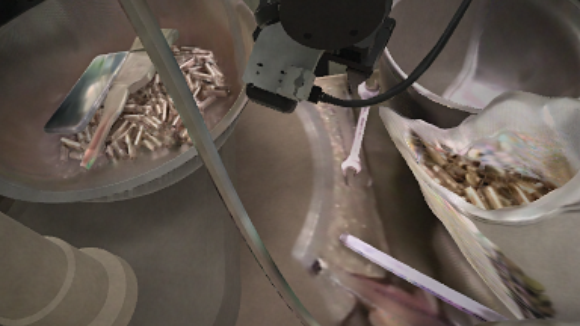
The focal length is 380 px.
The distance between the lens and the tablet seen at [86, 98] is 490 mm.
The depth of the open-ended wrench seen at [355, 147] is 509 mm.
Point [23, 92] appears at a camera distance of 508 mm.
